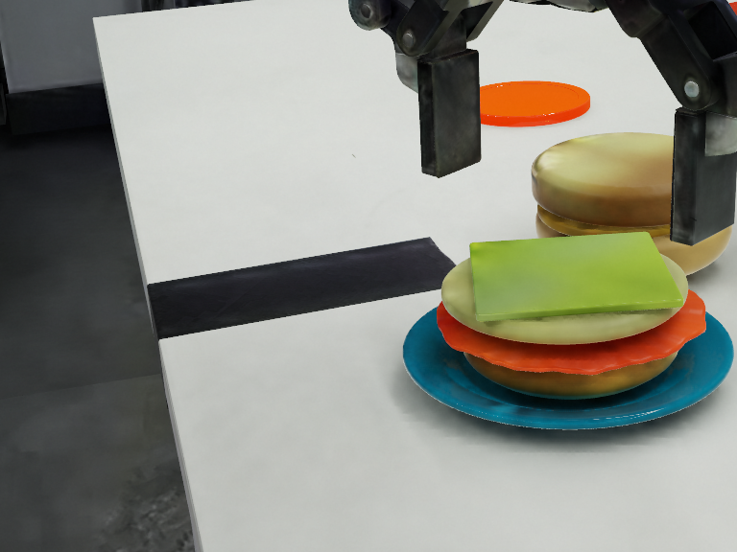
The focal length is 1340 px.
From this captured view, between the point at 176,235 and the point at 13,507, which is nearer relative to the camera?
the point at 176,235

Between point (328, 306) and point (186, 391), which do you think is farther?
point (328, 306)

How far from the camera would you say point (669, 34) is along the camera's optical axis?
1.111 ft

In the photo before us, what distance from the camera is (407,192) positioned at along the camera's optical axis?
1.883 ft

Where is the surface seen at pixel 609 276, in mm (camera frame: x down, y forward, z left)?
(0, 389, -70)

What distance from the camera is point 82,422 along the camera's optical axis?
2.027 metres

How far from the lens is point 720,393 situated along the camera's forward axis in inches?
15.46

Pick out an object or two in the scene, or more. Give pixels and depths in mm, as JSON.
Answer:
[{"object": "orange disc", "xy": [561, 101], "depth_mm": 668}, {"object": "pale green disc", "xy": [580, 333], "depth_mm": 366}, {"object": "green square slice", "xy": [564, 289], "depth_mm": 382}]

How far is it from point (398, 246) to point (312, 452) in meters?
0.154

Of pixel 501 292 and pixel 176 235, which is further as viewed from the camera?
pixel 176 235

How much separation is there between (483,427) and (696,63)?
0.388 ft

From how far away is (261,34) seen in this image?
34.67 inches

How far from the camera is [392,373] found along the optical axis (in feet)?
1.372

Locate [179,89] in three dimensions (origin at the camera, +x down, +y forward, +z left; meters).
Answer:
(-0.106, 0.760, 0.107)

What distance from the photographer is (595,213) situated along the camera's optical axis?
1.480 feet

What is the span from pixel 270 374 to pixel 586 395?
0.341 feet

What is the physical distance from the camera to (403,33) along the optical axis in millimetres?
406

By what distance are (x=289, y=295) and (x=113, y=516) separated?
137.2 centimetres
